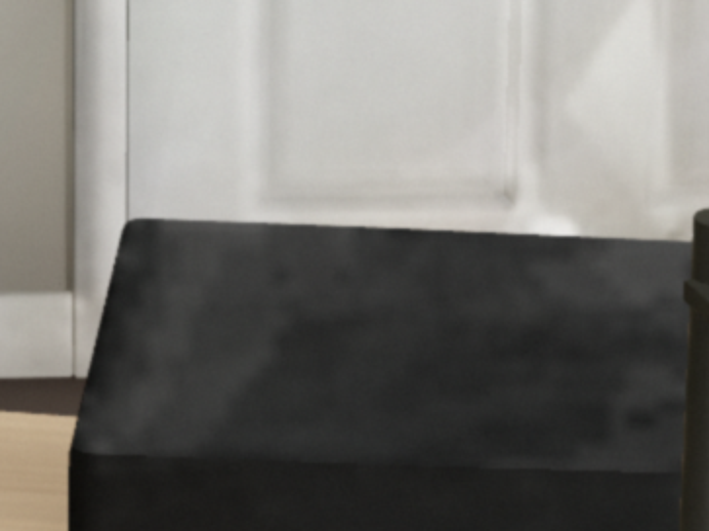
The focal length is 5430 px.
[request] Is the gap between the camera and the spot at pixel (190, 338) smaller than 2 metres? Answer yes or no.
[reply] No
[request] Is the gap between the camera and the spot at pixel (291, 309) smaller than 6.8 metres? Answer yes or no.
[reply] Yes
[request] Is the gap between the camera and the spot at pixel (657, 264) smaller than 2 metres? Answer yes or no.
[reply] No
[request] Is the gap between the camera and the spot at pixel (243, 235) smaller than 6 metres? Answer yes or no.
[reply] Yes
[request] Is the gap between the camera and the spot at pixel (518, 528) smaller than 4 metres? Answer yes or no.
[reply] Yes
